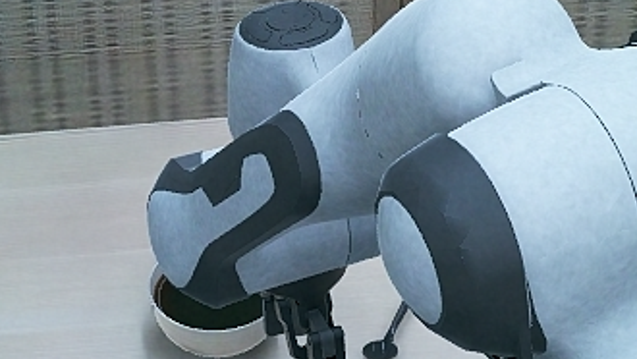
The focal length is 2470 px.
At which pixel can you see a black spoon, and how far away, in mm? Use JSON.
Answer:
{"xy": [379, 348], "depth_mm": 2099}

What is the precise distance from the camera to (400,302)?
2145 millimetres

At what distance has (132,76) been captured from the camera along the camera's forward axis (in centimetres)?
271.1

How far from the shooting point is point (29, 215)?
2234 mm

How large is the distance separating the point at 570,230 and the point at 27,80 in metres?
1.593

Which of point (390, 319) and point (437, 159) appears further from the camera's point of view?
point (390, 319)

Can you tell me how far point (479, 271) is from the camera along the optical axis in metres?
1.164

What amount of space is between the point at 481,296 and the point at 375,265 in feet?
3.318

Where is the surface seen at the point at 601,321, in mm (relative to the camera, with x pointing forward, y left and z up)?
(1209, -139, -70)

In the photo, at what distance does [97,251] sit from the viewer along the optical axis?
2.197 m

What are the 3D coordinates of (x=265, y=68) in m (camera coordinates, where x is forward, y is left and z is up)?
(1.597, 0.034, 0.072)

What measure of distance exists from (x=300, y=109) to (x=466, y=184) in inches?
9.69

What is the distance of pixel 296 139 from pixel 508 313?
25.0cm

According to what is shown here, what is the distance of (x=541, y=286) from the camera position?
117.9cm

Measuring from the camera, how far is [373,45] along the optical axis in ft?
4.385

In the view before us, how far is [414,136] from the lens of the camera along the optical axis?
129.5cm
